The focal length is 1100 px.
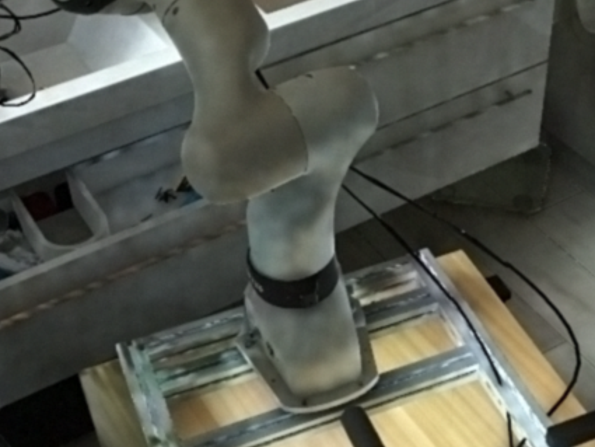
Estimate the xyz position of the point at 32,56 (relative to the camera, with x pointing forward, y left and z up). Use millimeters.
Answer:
(2131, 511, 322)

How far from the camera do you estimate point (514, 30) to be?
2263 millimetres

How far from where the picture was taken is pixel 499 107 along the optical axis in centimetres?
237.5

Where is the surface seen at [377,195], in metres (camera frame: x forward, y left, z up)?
(2.330, -0.170, 0.060)

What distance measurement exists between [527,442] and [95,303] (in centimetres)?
69.1

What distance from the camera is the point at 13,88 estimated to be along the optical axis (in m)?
2.059

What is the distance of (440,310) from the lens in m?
1.565

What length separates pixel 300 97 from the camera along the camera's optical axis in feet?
4.185

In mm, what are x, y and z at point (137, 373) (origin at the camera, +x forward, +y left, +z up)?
(1512, 219, -206)

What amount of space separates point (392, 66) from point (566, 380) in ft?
2.713

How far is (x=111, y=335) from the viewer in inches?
68.90

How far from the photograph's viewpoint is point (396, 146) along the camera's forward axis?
2229 millimetres

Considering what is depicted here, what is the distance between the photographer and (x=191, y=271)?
1761mm

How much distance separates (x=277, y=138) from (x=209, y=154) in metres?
0.082

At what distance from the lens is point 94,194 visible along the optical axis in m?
2.014
